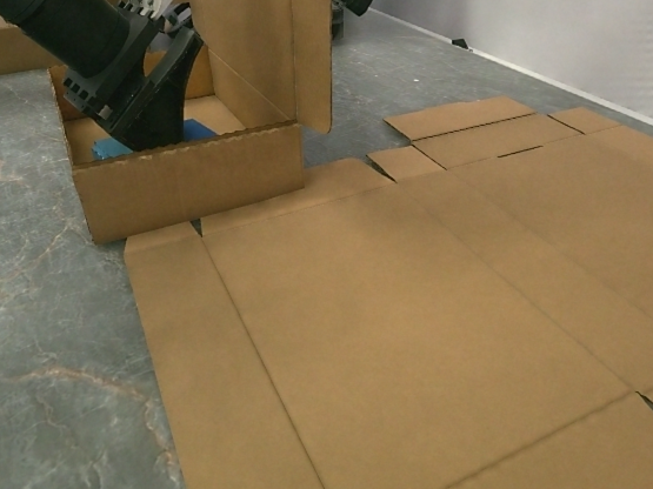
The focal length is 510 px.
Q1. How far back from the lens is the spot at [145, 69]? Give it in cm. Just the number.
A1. 58.3

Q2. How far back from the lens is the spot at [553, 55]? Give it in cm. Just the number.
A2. 72.0

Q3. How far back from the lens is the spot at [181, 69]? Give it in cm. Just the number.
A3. 39.5

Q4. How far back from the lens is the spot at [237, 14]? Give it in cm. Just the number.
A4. 47.7

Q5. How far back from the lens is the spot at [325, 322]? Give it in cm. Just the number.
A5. 32.6

